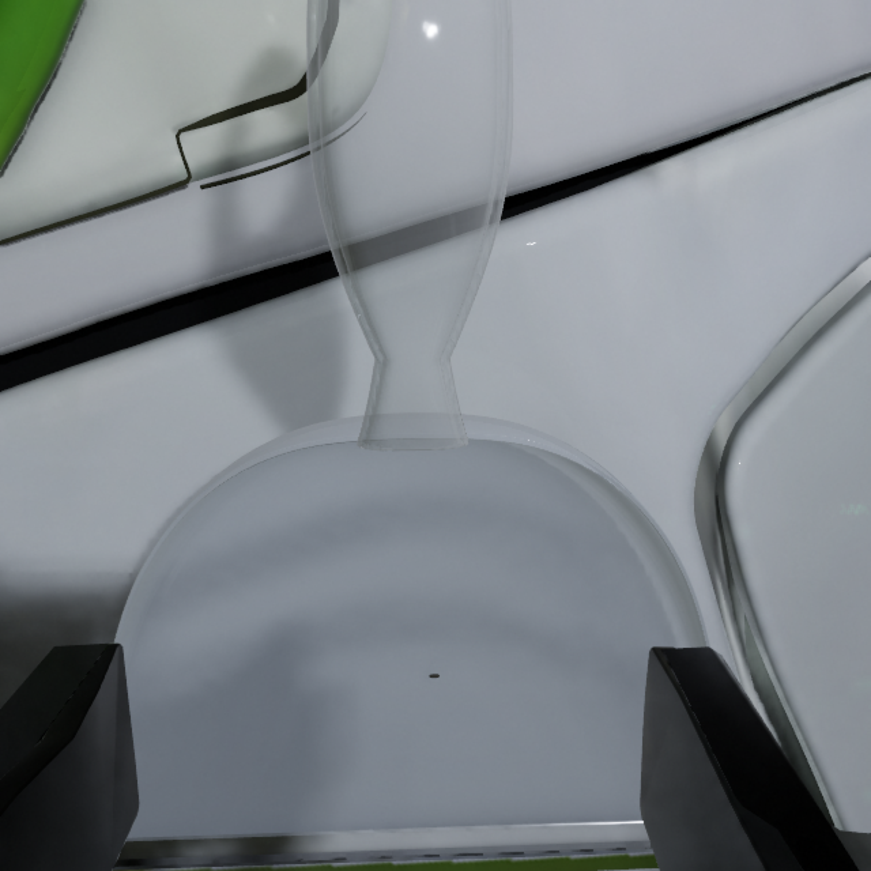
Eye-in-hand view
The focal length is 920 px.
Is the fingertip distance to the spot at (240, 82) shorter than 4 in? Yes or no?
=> No.
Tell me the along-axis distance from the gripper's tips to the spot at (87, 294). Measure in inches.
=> 6.3
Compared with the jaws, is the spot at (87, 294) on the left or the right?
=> left
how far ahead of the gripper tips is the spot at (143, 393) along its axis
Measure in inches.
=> 6.5
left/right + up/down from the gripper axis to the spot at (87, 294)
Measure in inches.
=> left: 3.6 / up: 1.0
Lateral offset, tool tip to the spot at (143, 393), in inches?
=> left: 3.1
